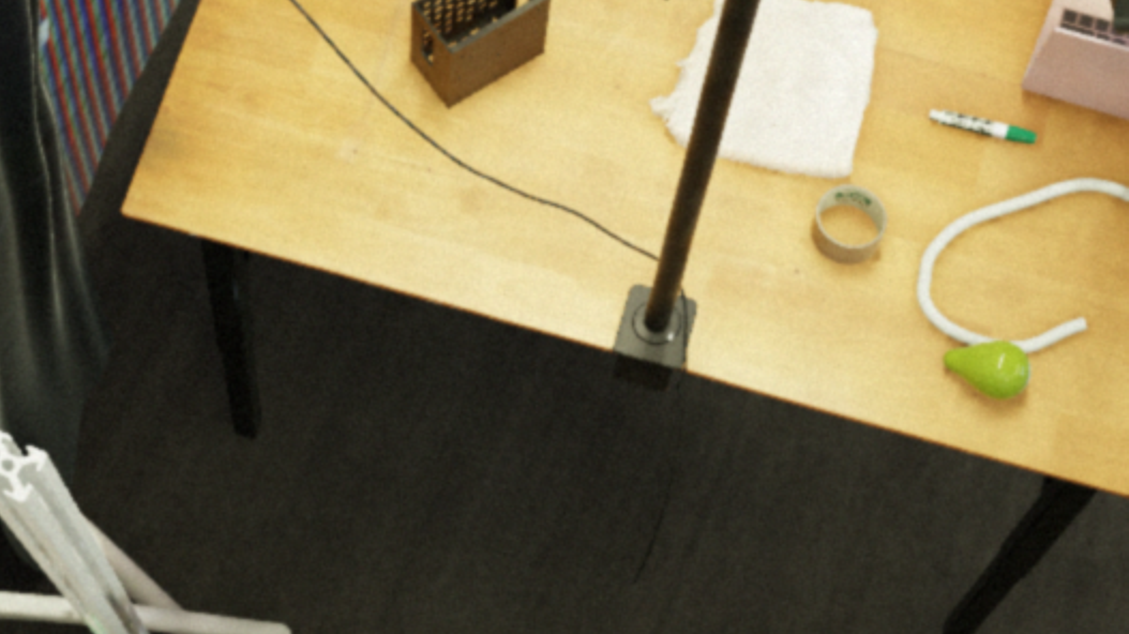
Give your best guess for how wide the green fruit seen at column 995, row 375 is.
Around 0.07 meters
